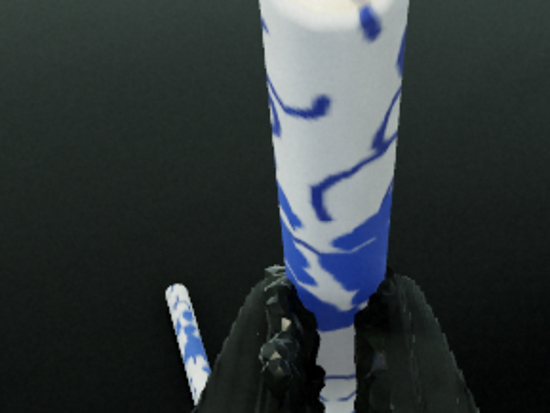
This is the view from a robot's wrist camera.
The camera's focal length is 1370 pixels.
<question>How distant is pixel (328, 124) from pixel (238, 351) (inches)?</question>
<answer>About 1.1 inches</answer>
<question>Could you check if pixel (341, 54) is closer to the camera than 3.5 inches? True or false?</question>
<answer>True</answer>
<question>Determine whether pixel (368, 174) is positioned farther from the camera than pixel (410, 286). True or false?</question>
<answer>False</answer>
